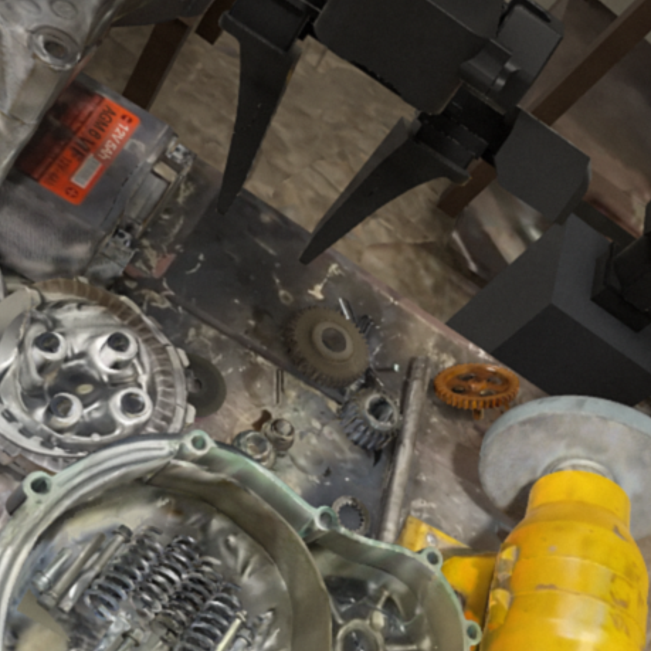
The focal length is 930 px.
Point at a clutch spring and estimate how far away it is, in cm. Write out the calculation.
Pixel: (182, 556)
Edge pixels: (136, 610), (194, 539)
Apparent size = sqrt((194 - 136)^2 + (610 - 539)^2) = 92 px
Physical size: about 3.9 cm
Depth = focal length * physical size / apparent size = 930 * 3.9 / 92 = 39.4 cm
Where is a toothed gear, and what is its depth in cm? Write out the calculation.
Pixel: (321, 360)
Edge pixels: (295, 315), (358, 378)
Apparent size = sqrt((358 - 295)^2 + (378 - 315)^2) = 89 px
Physical size: about 6.0 cm
Depth = focal length * physical size / apparent size = 930 * 6.0 / 89 = 62.7 cm
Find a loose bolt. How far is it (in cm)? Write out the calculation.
Pixel: (82, 559)
Edge pixels: (41, 606), (106, 538)
Apparent size = sqrt((106 - 41)^2 + (606 - 538)^2) = 94 px
Physical size: about 3.9 cm
Depth = focal length * physical size / apparent size = 930 * 3.9 / 94 = 38.6 cm
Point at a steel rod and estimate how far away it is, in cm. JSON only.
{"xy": [420, 386], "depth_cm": 65.0}
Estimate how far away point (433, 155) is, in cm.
34.2
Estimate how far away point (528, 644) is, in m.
0.457
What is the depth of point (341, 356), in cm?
61.6
